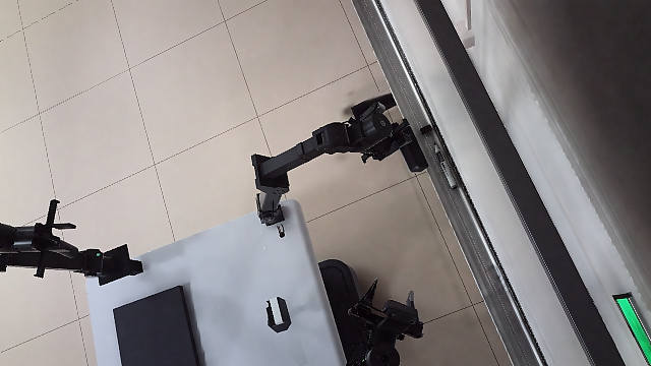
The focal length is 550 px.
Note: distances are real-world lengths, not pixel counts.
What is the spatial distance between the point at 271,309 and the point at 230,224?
1.177 feet

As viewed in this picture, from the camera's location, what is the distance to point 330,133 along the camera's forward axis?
123.4 cm

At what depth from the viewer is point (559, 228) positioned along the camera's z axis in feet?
6.87

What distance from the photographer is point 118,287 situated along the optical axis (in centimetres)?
188.1

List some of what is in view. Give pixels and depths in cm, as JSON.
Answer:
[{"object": "white marker", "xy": [453, 186], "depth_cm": 141.9}]

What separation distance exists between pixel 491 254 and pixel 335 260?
104.8cm

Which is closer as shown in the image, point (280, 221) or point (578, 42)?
point (578, 42)

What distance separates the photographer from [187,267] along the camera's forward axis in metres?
1.83

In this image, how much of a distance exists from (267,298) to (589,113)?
1057mm

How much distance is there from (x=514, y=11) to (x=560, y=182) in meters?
0.60

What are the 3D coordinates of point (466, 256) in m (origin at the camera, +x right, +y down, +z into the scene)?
(0.351, 0.184, 1.371)

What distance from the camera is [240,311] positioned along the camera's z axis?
174.1 centimetres

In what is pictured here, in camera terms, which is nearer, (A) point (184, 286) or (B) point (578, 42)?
(B) point (578, 42)

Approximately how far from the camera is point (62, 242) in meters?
1.25

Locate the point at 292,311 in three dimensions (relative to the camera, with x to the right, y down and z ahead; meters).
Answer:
(-0.102, 0.398, 1.701)

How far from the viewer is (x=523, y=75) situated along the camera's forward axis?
1695 millimetres

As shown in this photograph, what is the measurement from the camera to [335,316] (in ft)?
7.43

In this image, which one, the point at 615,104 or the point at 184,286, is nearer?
the point at 615,104
